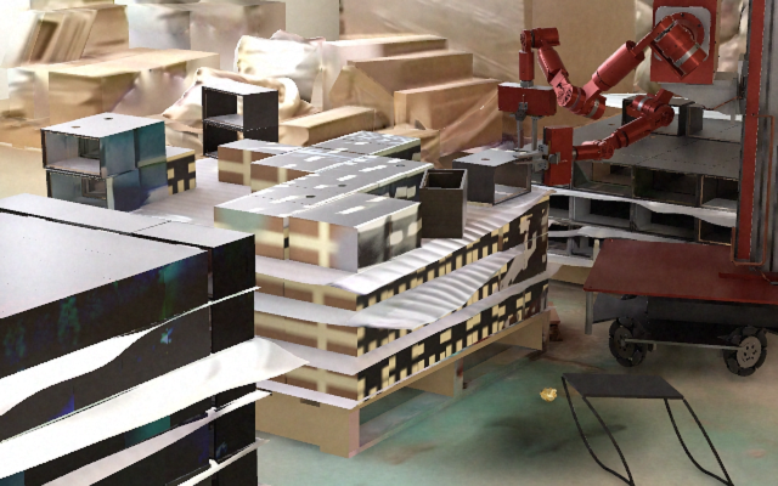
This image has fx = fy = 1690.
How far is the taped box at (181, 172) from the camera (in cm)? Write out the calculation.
True span ≈ 12.9 cm
Endpoints: (180, 147), (182, 191)
Span in the image = sqrt((182 - 180)^2 + (191 - 147)^2) = 44 px
Depth = focal length * true span / span in the image = 1690 * 12.9 / 44 = 495.5 cm
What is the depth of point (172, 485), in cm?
333.1
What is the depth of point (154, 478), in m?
3.280
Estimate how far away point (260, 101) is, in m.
5.085
